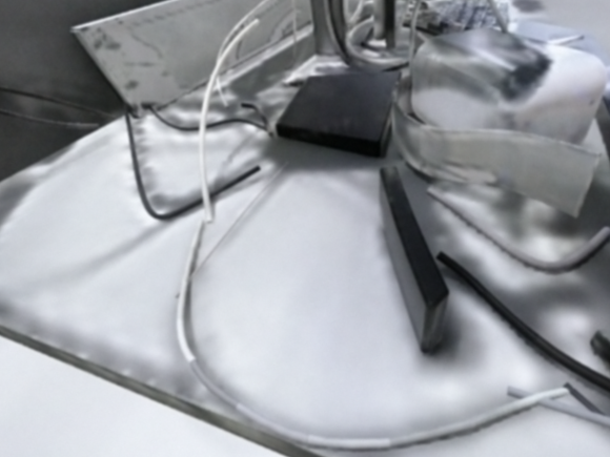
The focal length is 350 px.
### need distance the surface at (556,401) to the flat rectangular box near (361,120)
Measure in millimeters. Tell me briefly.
It's about 310 millimetres.

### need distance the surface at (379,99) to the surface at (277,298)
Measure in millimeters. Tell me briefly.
It's about 290 millimetres.

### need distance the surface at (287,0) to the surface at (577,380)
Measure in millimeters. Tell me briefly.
It's about 915 millimetres.

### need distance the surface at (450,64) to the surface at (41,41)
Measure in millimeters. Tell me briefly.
It's about 472 millimetres.

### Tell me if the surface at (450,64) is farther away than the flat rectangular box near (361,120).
No.

